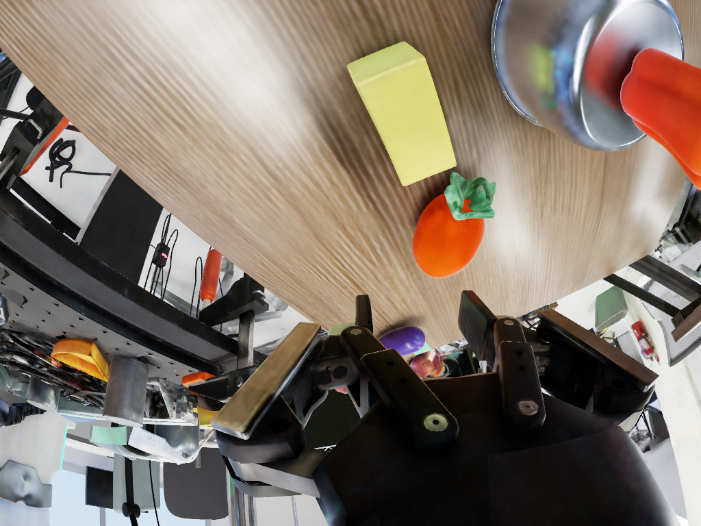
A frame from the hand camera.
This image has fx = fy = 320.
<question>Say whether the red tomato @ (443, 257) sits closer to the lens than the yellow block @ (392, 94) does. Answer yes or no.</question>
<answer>No</answer>
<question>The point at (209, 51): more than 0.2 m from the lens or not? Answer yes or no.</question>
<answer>No</answer>
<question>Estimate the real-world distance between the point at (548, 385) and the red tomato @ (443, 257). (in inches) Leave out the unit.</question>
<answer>3.7</answer>
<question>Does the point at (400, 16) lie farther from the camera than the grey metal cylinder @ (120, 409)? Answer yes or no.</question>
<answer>No</answer>
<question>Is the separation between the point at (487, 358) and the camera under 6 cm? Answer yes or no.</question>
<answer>No</answer>
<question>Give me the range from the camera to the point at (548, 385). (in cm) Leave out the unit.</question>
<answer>10.9</answer>
